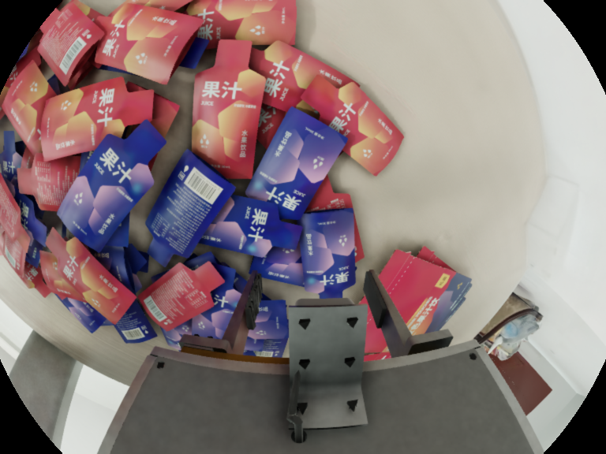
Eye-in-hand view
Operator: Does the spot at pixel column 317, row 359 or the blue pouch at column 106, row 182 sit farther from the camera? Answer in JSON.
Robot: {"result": "blue pouch at column 106, row 182"}
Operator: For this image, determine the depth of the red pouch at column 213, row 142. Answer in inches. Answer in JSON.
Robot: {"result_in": 7.5}
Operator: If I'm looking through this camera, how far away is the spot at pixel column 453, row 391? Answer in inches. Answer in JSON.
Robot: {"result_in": 2.4}
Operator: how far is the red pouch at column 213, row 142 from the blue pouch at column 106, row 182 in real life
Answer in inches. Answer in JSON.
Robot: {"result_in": 4.3}
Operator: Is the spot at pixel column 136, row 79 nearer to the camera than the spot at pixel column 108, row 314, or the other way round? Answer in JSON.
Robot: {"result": "spot at pixel column 136, row 79"}
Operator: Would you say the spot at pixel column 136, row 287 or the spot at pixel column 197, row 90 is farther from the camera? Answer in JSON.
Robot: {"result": "spot at pixel column 136, row 287"}
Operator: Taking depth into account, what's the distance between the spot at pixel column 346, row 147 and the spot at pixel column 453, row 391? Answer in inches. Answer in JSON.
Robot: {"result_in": 9.0}
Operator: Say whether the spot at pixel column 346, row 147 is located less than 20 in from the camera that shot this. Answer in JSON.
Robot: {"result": true}
